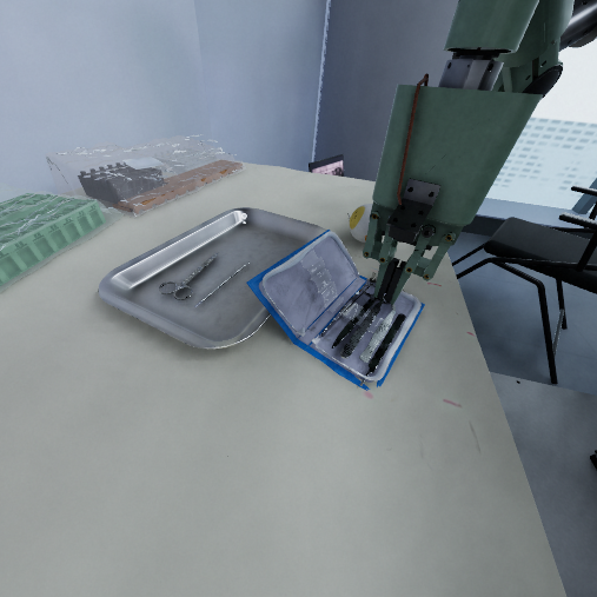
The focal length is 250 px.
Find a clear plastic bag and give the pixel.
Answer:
[128,185]

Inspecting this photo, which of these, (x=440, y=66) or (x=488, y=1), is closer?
(x=488, y=1)

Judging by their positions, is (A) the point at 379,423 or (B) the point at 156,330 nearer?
(A) the point at 379,423

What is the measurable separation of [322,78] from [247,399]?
1810 mm

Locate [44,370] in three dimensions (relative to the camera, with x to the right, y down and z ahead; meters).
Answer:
(-0.238, 0.067, 0.235)

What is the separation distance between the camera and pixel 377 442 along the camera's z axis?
20.9cm

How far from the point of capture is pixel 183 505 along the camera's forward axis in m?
0.17

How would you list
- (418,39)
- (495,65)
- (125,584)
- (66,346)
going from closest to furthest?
(125,584), (495,65), (66,346), (418,39)

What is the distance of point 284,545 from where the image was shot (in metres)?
0.16

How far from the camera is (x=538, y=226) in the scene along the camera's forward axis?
126.3cm

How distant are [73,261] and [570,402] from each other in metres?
1.14

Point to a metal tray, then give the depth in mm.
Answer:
[178,258], 377 mm

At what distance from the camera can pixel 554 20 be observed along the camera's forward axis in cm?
23.7

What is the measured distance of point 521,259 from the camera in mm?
1039

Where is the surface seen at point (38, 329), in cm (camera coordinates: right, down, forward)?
(-27.9, 3.3, 27.0)

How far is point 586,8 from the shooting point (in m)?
0.33

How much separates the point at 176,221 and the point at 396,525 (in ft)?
1.71

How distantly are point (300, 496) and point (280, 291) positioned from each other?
183 mm

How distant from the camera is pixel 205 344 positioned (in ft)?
0.79

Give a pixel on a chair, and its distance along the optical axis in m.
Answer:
(531, 246), 1.088 m

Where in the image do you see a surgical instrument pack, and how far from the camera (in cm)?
[307,276], 30.6 cm
